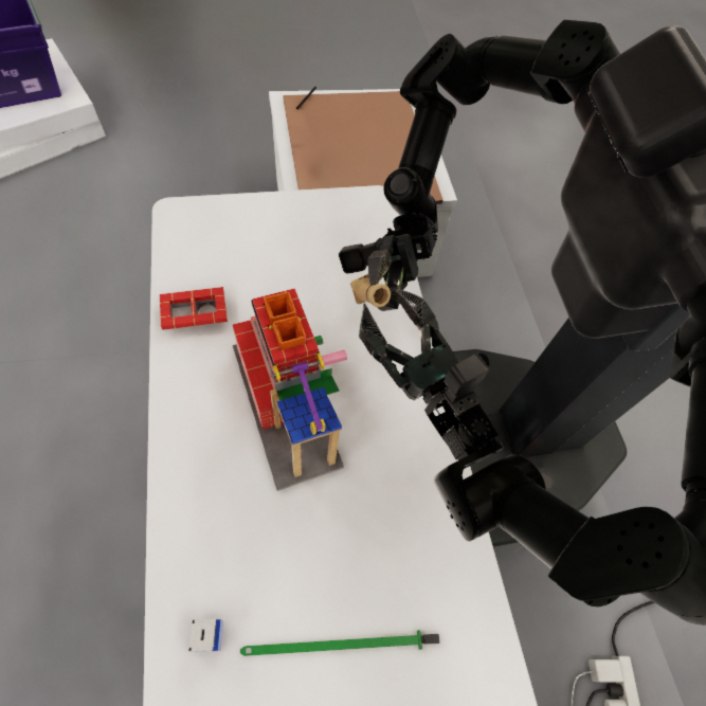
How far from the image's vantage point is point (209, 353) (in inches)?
44.06

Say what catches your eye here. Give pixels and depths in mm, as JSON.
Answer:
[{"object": "chimney pot", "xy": [377, 297], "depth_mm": 875}, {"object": "long green bar", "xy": [349, 645], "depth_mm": 869}, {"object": "chimney flue liner", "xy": [284, 309], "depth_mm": 903}, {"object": "power strip", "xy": [630, 705], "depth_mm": 1487}]

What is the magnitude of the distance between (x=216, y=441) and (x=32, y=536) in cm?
103.2

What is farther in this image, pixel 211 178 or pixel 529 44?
pixel 211 178

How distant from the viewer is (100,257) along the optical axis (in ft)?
7.198

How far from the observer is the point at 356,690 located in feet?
2.768

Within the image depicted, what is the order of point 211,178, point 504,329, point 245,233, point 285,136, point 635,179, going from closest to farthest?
point 635,179
point 245,233
point 285,136
point 504,329
point 211,178

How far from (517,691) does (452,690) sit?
0.344 feet

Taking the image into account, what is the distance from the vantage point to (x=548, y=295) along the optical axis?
2.249 meters

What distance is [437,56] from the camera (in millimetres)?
1027

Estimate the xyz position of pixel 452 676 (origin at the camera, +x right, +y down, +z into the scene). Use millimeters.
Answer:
(159, 518, 862)

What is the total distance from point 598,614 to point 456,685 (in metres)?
1.025

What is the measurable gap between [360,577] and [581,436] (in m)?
0.842

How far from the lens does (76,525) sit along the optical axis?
66.26 inches

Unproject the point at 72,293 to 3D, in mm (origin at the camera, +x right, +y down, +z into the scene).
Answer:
(-1083, -229, 2101)

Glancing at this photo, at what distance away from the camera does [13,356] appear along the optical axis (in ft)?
6.409

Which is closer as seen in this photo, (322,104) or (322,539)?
(322,539)

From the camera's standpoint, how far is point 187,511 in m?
0.959
